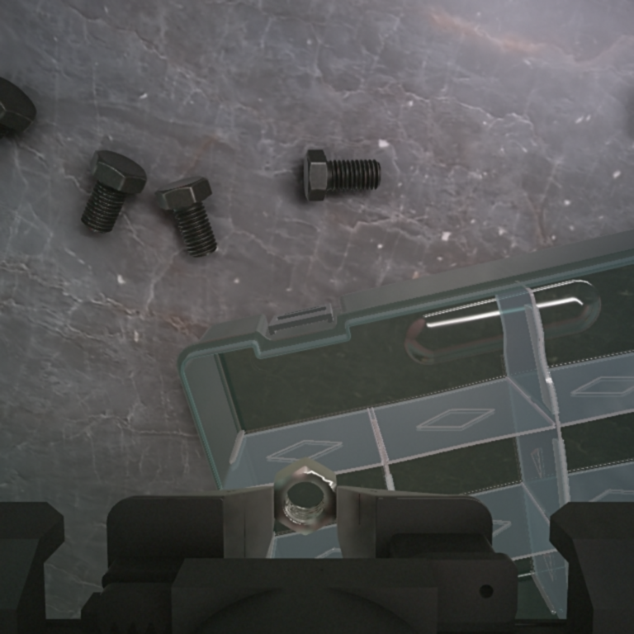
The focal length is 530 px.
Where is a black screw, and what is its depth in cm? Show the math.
Location: (105, 207)
Opposite edges: (94, 231), (124, 156)
Size in pixels = √((124 − 94)² + (231 − 156)²) = 81 px
True size ≈ 3.7 cm
Depth = focal length × true size / size in pixels = 530 × 3.7 / 81 = 24.2 cm
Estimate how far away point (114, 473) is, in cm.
29.2
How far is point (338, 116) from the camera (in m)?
0.242
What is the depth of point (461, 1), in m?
0.230
